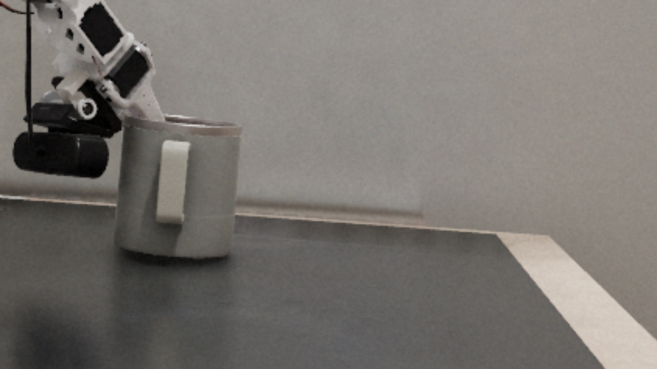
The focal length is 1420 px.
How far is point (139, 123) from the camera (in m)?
1.033
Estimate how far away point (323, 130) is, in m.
1.280
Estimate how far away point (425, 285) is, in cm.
103.5
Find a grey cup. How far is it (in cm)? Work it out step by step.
Pixel: (193, 189)
Endpoints: (118, 181), (236, 192)
Span in pixels = sqrt((236 - 118)**2 + (192 - 181)**2) = 119 px
Physical span ~ 8.7 cm
Depth = focal length * physical span / span in pixels = 1420 * 8.7 / 119 = 103.8 cm
